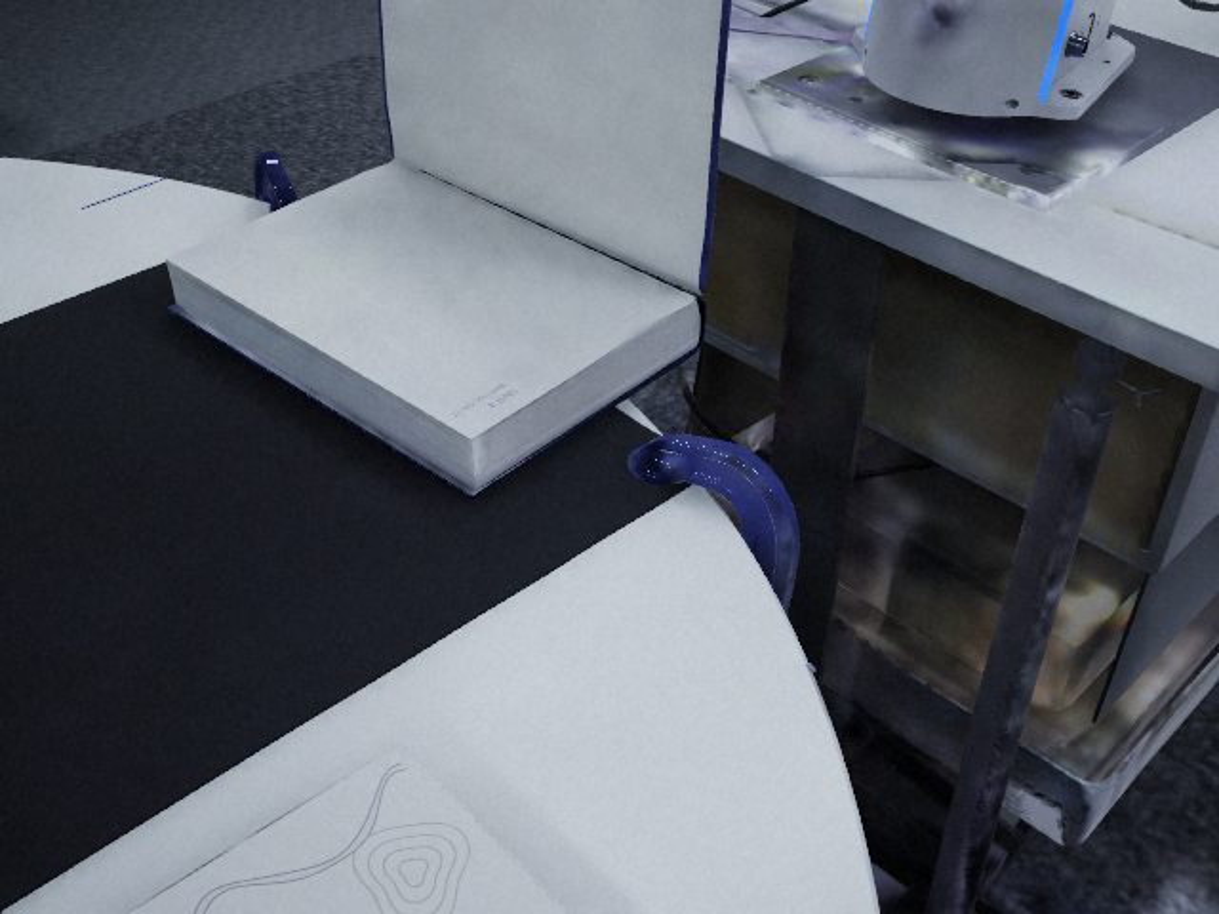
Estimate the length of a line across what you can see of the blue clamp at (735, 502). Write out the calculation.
Real size ≈ 9.1 cm
Edges: (662, 436), (797, 559)
Apparent size = √((797 - 662)² + (559 - 436)²) = 183 px
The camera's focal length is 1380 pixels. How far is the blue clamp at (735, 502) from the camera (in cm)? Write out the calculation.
Depth = focal length × real size / apparent size = 1380 × 9.1 / 183 = 68.6 cm
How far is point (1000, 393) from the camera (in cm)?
108.8
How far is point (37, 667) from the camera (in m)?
0.591
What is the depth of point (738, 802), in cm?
54.6
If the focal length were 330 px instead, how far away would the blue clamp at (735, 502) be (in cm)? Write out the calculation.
Depth = focal length × real size / apparent size = 330 × 9.1 / 183 = 16.4 cm
